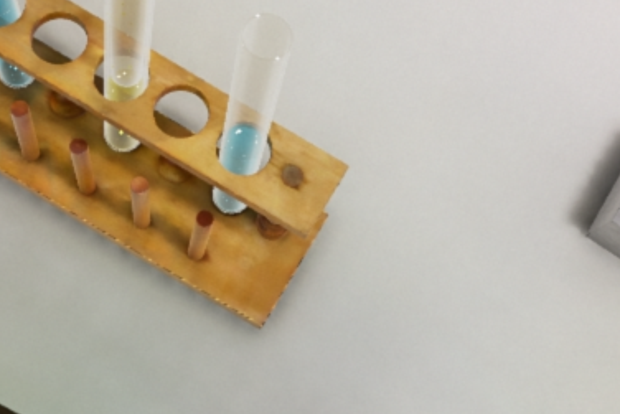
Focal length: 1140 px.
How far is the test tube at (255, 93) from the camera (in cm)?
39.7
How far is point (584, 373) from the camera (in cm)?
55.1
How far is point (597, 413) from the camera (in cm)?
54.6
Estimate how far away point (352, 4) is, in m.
0.58
